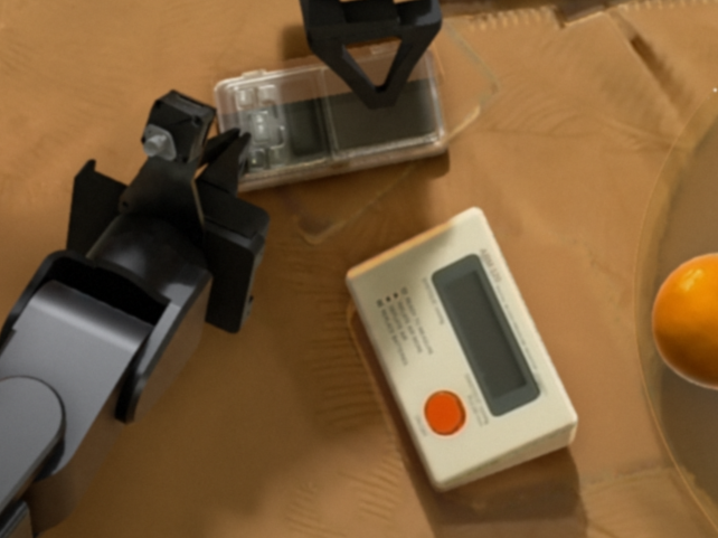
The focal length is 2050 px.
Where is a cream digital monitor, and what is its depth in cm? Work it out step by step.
Location: (437, 283)
Edge pixels: (412, 237), (510, 466)
Apparent size = √((510 - 412)² + (466 - 237)²) = 249 px
Real size ≈ 12.8 cm
Depth = focal length · real size / apparent size = 2050 · 12.8 / 249 = 105.4 cm
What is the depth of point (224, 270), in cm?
102.9
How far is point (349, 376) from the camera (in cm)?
108.9
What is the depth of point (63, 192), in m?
1.136
